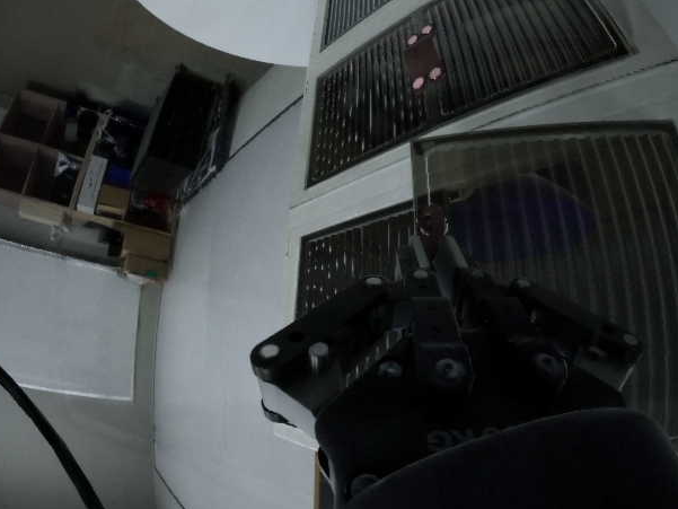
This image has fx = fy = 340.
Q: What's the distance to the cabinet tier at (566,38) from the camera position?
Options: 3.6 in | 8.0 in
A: 8.0 in
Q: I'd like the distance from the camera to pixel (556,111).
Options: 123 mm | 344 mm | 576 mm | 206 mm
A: 206 mm
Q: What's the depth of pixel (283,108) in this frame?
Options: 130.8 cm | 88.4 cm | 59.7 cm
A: 130.8 cm
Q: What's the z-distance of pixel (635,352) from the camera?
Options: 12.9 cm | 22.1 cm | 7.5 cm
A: 7.5 cm
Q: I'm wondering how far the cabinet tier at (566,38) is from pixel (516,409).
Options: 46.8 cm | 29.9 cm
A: 29.9 cm
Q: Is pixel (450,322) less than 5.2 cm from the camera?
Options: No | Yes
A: No
